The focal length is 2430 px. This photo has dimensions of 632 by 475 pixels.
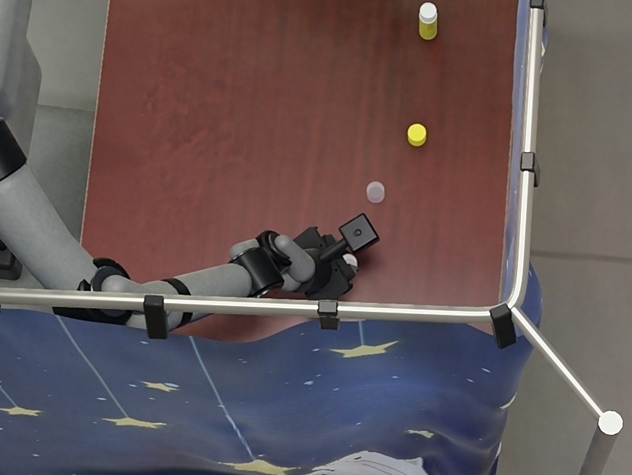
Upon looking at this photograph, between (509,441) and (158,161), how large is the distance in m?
0.947

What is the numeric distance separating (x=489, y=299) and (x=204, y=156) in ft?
1.499

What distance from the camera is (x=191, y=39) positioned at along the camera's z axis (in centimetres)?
352.3

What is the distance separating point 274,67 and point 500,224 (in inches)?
15.73

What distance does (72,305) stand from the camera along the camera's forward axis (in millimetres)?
2353

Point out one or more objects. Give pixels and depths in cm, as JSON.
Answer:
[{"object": "yellow glue stick", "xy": [429, 31], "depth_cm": 347.4}]

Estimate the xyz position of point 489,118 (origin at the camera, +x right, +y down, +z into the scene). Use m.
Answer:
(0.248, -0.169, 3.472)

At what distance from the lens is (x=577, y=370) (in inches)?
162.41

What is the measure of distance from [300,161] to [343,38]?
0.194 m

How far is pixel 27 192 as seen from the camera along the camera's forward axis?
288.3cm

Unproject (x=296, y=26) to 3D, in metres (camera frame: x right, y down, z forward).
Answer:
(-0.029, -0.305, 3.521)

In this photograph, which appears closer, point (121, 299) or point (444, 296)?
point (121, 299)

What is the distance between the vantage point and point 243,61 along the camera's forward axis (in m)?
3.511

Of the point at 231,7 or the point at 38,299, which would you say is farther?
the point at 231,7

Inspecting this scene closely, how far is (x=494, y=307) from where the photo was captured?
2327 mm

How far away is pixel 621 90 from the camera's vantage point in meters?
4.248

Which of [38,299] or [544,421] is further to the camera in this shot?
[544,421]

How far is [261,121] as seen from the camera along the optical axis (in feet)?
11.438
